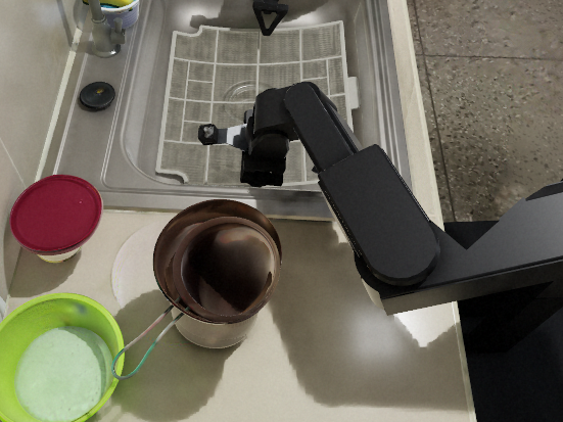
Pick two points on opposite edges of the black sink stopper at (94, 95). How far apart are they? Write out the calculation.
Real size ≈ 5.9 cm
Edges: (79, 95), (115, 95)
Size in pixels = 115 − 79 = 36 px
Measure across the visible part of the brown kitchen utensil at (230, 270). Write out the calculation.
Real size ≈ 12.0 cm
Edges: (171, 270), (279, 270)
Size in pixels = 279 − 171 = 108 px
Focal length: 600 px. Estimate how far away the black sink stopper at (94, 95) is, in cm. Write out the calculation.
Distance from the camera = focal length × real size ÷ size in pixels = 600 × 5.9 ÷ 36 = 98.3 cm
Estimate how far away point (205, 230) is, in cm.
69.9
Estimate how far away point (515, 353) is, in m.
1.485
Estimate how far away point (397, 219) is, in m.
0.649
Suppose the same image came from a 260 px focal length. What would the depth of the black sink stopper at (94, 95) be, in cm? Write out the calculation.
Distance from the camera = focal length × real size ÷ size in pixels = 260 × 5.9 ÷ 36 = 42.6 cm
